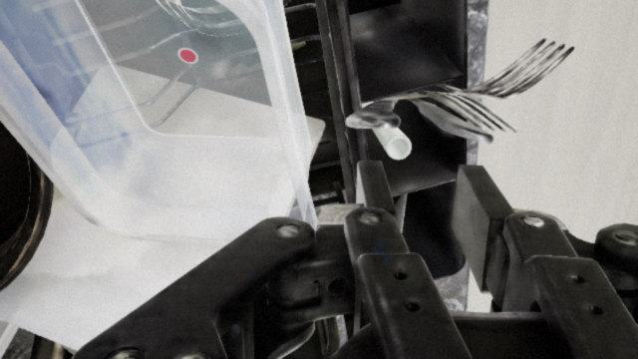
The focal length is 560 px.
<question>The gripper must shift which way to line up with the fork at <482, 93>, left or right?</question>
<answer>right</answer>
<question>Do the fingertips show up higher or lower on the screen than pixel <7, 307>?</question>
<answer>higher</answer>
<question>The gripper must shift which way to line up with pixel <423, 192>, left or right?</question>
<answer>right</answer>
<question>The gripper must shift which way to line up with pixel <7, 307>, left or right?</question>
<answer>left</answer>
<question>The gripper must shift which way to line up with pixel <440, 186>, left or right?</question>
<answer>right</answer>
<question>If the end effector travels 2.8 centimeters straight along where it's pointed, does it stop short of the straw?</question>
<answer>yep</answer>
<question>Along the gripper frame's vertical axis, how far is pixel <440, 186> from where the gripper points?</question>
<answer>down: 9.2 centimeters</answer>
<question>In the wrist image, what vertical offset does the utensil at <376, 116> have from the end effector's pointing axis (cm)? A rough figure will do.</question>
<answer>up: 1 centimeter</answer>
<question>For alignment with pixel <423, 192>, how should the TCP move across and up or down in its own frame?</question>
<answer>right: 5.2 centimeters; down: 11.7 centimeters</answer>
